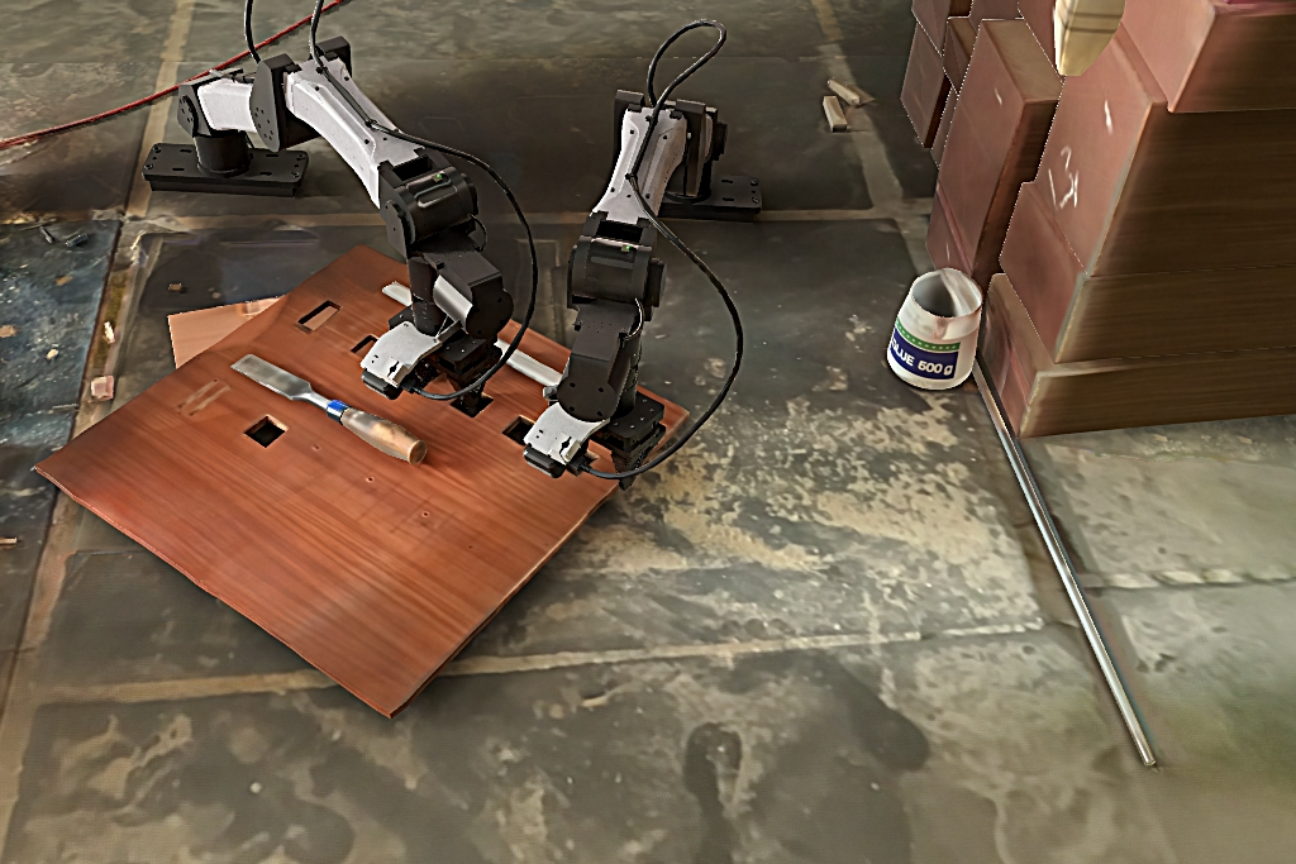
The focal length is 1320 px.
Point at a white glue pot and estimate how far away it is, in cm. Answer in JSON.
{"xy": [933, 323], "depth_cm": 149.1}
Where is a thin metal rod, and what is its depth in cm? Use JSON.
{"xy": [1142, 743], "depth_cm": 124.1}
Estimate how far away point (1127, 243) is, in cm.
133.3
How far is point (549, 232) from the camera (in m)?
1.71
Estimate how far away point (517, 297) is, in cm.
161.8
